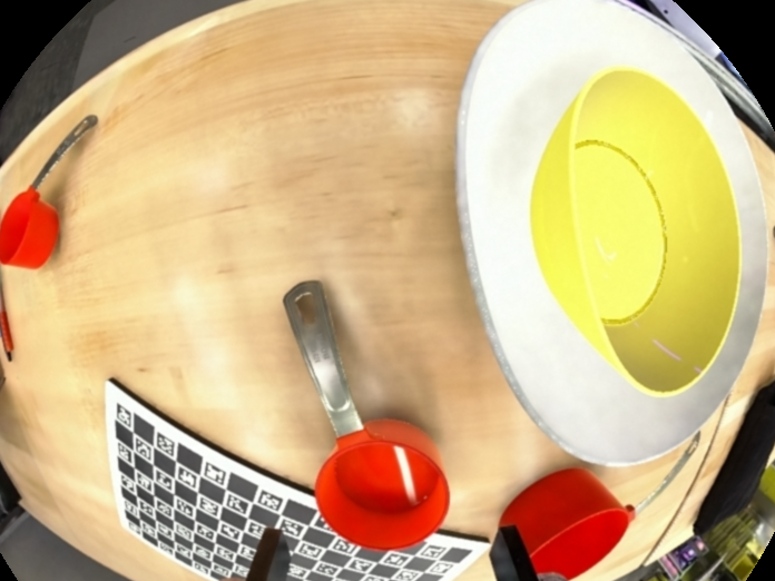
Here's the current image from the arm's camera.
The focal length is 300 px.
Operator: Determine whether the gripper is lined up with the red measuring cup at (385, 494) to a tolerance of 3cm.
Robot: yes
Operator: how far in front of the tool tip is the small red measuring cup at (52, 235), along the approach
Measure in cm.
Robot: The small red measuring cup at (52, 235) is 4.0cm ahead.
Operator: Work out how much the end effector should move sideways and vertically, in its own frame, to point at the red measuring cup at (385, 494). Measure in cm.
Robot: In the gripper's own frame, pointing the fingers straight at the red measuring cup at (385, 494) calls for a shift of 0.1cm to the left and 1.6cm down.
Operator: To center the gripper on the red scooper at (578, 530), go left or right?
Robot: The red scooper at (578, 530)? right.
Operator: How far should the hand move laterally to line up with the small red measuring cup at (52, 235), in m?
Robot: From here, 0.238m to the left.
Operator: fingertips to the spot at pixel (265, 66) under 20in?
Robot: yes
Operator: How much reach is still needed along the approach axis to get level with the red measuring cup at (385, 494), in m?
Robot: That'd be 0.039m.
